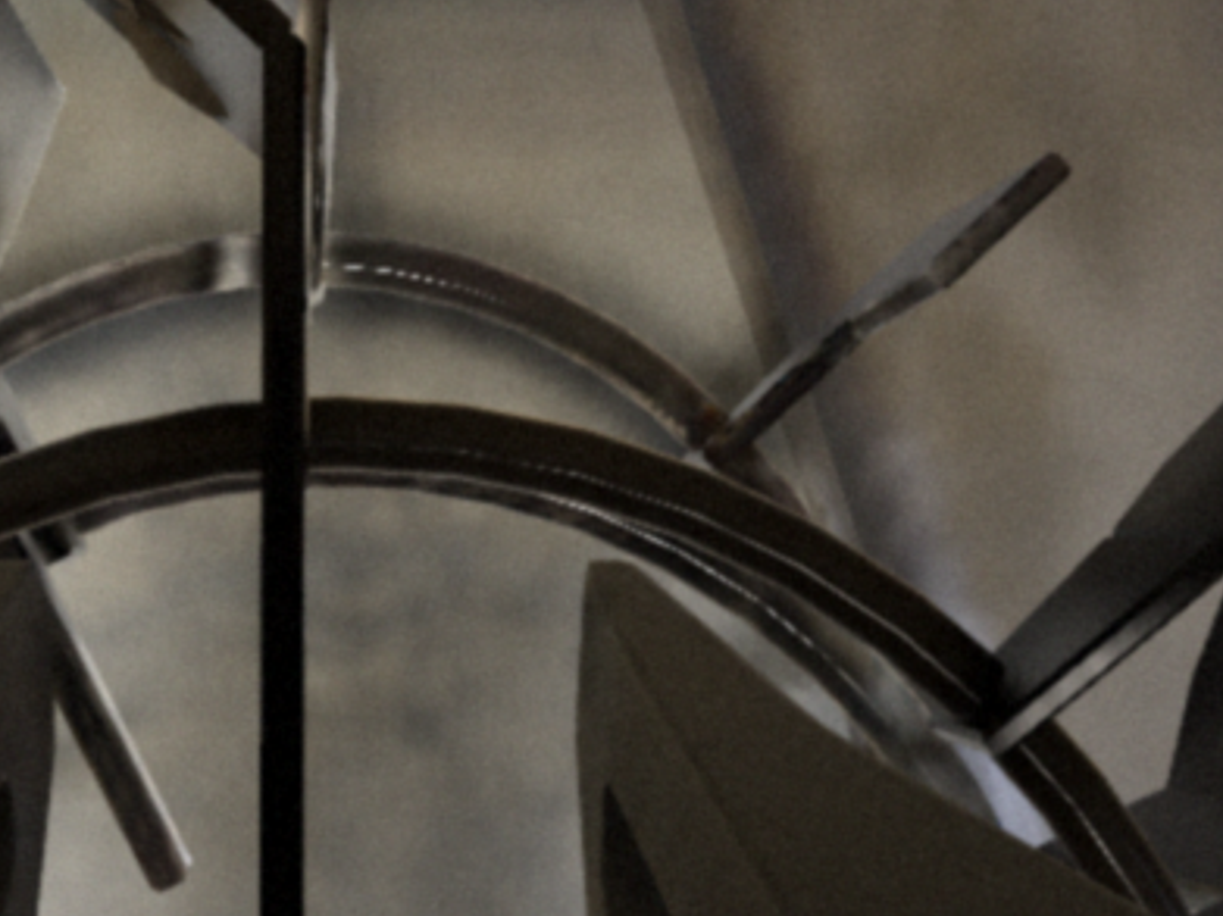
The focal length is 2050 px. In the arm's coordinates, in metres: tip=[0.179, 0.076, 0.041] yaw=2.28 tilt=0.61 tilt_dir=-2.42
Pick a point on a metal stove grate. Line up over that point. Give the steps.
Metal stove grate: pixel (380, 261)
Spot straight below the gripper: (353, 592)
Offset right in the picture ≈ 0.003 m
Offset up in the picture ≈ 0.041 m
Picture right, in the arm's axes = (cos(yaw), sin(yaw)) = (cos(2.28), sin(2.28)) = (-0.651, 0.759)
Picture up, in the arm's axes = (-sin(yaw), cos(yaw)) = (-0.759, -0.651)
Move = offset right × picture right + offset up × picture up = 0.003 × (-0.651, 0.759) + 0.041 × (-0.759, -0.651) = (-0.033, -0.024) m
Goal = tip + move = (0.179, 0.076) + (-0.033, -0.024) = (0.146, 0.052) m
Length of the move = √((-0.033)² + (-0.024)²) = 0.041 m
Already lined up (within 0.02 m)? 0.041 ≥ 0.02, so no
